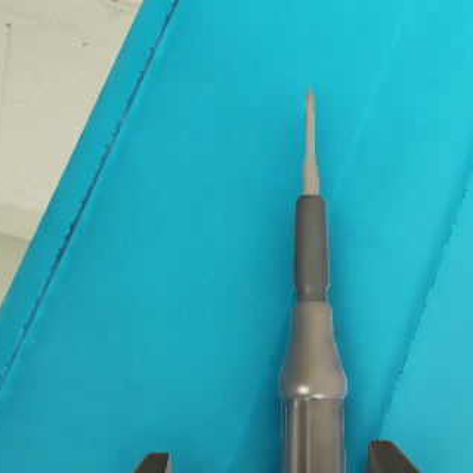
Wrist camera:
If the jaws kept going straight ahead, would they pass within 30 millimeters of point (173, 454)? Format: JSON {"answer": true}
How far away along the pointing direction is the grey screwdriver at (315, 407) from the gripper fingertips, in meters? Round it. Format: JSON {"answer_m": 0.01}
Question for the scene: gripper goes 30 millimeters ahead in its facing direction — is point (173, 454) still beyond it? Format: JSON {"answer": false}
